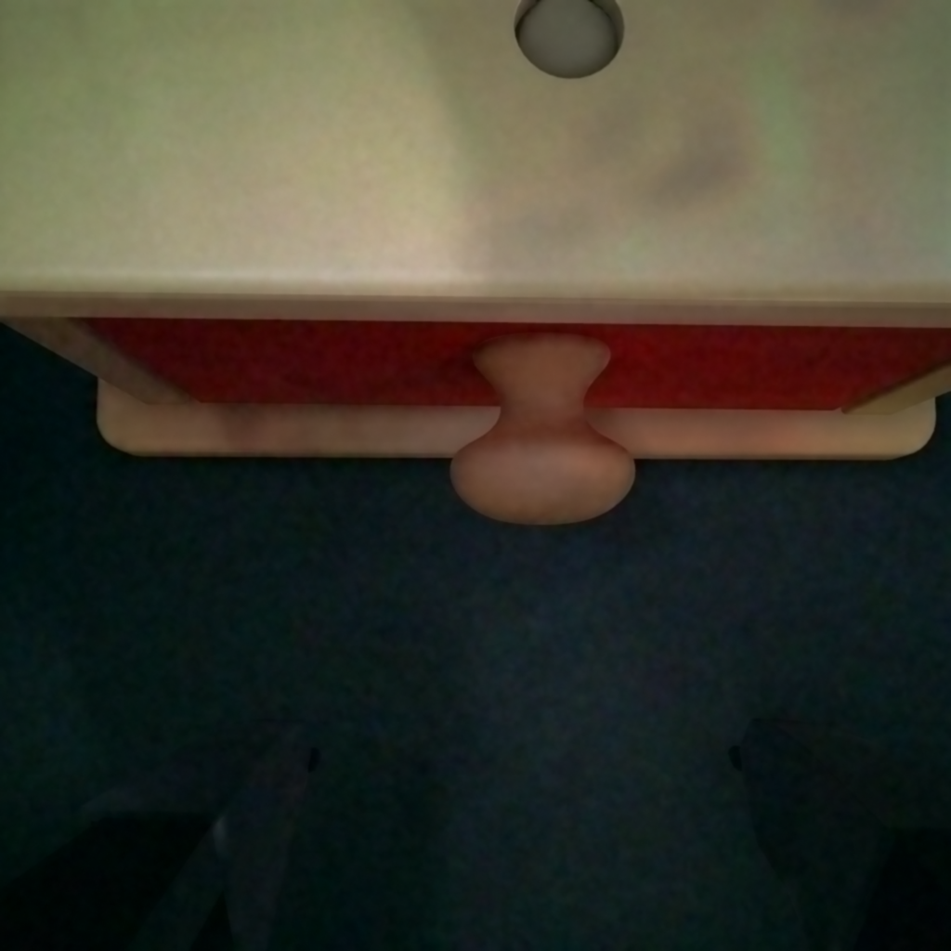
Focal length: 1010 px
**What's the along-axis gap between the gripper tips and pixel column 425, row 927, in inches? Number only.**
1.4

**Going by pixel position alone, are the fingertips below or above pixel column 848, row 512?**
Below

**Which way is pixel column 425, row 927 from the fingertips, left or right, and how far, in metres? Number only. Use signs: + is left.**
0.015

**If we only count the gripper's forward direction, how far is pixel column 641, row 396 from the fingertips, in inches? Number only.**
2.3

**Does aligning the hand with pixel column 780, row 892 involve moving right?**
Yes

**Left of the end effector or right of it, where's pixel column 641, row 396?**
right

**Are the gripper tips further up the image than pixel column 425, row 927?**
Yes

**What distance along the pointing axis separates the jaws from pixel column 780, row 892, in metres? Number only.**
0.039

